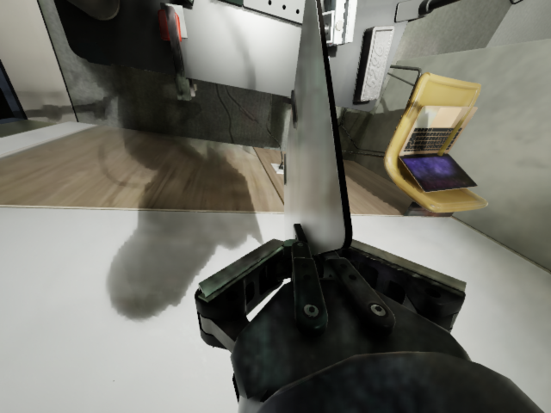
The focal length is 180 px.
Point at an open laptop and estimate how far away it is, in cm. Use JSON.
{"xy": [436, 169], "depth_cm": 81.8}
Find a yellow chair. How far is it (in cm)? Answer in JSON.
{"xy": [434, 87], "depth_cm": 69.2}
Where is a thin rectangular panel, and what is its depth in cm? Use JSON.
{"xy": [328, 206], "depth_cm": 8.6}
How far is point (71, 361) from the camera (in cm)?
23.3
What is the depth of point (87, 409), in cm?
20.3
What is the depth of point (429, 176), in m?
0.78
